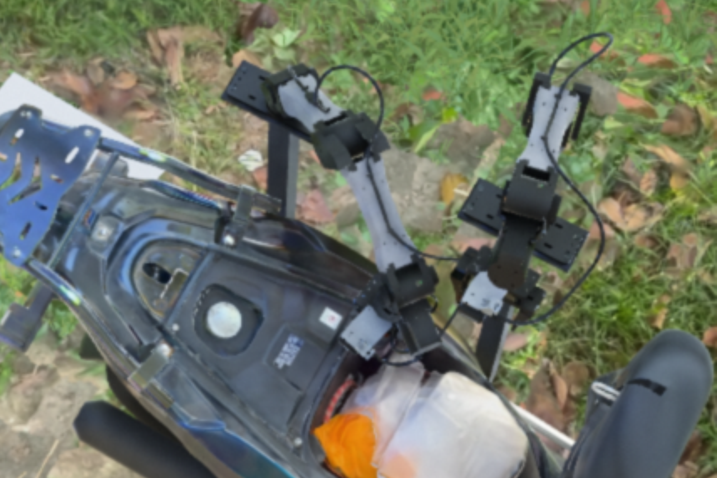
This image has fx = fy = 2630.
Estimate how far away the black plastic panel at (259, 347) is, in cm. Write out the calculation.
Physical size ≈ 28.5 cm
Edge pixels: (174, 310), (326, 376)
Size in the image = √((326 − 174)² + (376 − 310)²) = 166 px
Distance from the camera = focal length × physical size / size in the image = 2630 × 28.5 / 166 = 451.5 cm
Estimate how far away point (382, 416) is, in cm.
442.5
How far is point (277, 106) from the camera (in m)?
4.416
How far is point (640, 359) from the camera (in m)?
3.827
